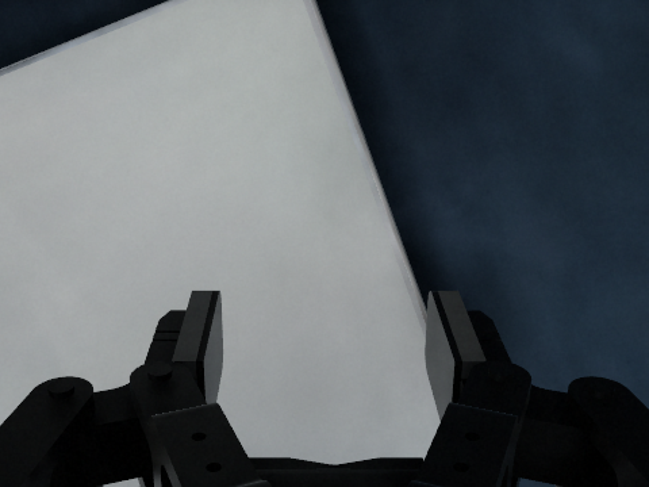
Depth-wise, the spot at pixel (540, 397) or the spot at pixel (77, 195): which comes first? It looks like the spot at pixel (540, 397) is nearer.
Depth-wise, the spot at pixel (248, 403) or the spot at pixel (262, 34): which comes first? It looks like the spot at pixel (262, 34) is nearer.
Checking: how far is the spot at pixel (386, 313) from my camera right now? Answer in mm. 264 millimetres, roughly.
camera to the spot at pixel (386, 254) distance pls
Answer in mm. Roughly 258 millimetres from the viewpoint.
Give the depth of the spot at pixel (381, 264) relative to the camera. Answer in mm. 259 millimetres, roughly.
